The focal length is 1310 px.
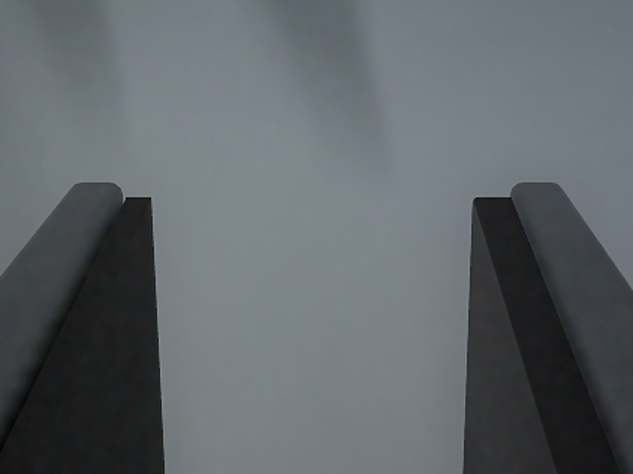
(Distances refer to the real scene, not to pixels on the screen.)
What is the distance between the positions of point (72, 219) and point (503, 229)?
0.104 ft

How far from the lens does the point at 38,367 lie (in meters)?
0.075

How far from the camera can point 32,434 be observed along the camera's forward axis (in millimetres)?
67

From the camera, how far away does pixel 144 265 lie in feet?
0.329

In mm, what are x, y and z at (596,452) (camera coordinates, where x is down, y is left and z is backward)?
(11, -14, -65)

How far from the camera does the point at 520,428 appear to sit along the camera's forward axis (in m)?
0.077

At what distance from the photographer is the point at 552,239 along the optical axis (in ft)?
0.299

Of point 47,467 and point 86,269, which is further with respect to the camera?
point 86,269

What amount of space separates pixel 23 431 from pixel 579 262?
0.039 metres

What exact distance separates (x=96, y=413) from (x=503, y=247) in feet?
0.101

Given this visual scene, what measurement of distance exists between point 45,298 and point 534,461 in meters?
0.032

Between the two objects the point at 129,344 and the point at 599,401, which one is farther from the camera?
the point at 129,344

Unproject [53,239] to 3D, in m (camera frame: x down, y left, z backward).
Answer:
(0.000, 0.018, -0.092)

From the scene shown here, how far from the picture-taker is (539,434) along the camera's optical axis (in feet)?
0.227

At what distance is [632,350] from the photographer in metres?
0.074

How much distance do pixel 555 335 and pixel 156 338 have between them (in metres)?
0.040

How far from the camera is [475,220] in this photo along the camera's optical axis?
0.102 meters

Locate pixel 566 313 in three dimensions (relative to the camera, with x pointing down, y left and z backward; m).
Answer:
(0.005, -0.015, -0.080)

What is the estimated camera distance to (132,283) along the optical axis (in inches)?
3.72
